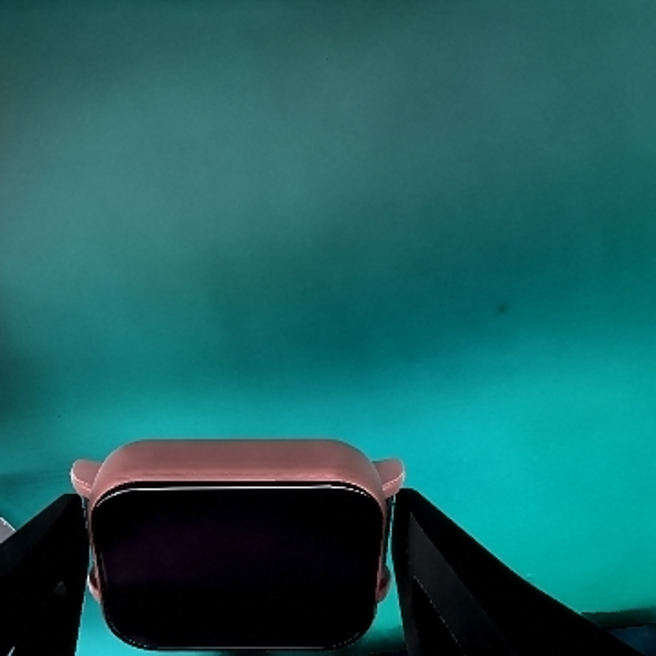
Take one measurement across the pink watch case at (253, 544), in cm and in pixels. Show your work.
Physical size ≈ 4.6 cm
Edge pixels: (89, 544), (388, 544)
Apparent size = 388 − 89 = 299 px
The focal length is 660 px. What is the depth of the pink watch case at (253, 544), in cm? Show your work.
Distance from the camera = focal length × physical size ÷ apparent size = 660 × 4.6 ÷ 299 = 10.2 cm
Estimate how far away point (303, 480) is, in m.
0.097
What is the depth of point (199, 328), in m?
0.172
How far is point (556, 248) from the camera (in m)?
0.160
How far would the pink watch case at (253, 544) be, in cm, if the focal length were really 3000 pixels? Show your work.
Distance from the camera = focal length × physical size ÷ apparent size = 3000 × 4.6 ÷ 299 = 46.2 cm
